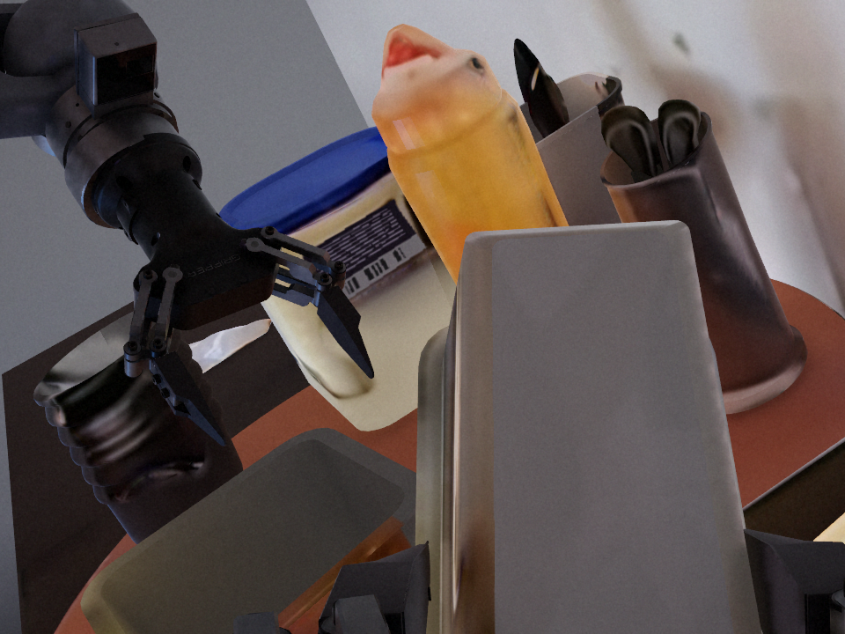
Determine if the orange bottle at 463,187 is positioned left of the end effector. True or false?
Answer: true
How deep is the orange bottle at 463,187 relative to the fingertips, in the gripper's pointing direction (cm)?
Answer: 39.1 centimeters
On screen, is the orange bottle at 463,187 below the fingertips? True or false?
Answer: false
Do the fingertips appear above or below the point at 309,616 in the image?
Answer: above
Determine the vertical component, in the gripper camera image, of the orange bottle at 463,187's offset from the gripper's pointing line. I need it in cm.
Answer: up by 6.8 centimeters
